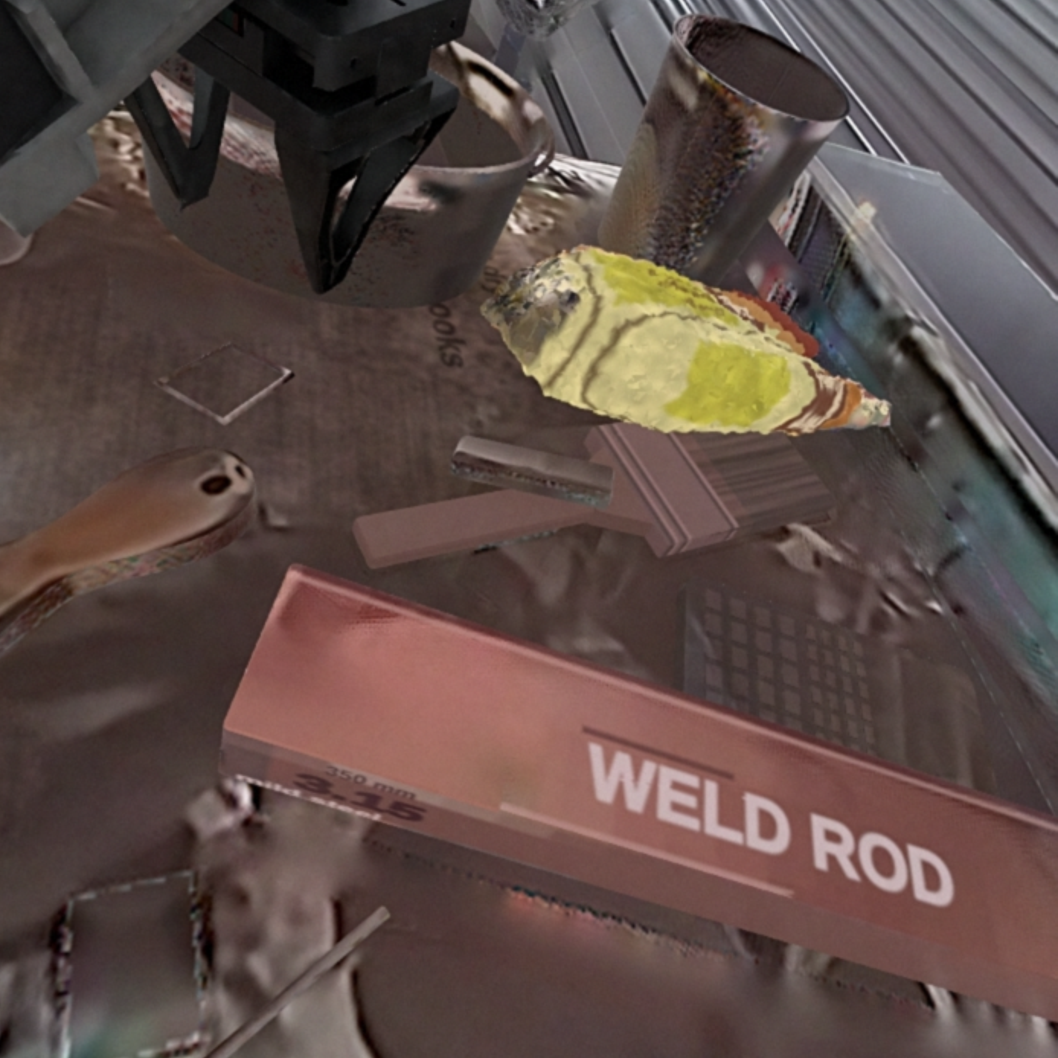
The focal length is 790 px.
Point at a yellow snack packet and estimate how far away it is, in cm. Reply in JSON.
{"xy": [651, 317], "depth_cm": 37.2}
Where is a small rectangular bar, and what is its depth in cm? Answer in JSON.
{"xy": [509, 474], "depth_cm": 34.5}
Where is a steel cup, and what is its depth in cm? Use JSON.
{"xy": [746, 99], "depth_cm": 39.6}
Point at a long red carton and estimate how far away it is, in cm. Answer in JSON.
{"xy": [897, 834], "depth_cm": 27.2}
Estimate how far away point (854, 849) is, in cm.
26.4
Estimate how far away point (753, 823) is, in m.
0.258
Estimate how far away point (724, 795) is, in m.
0.261
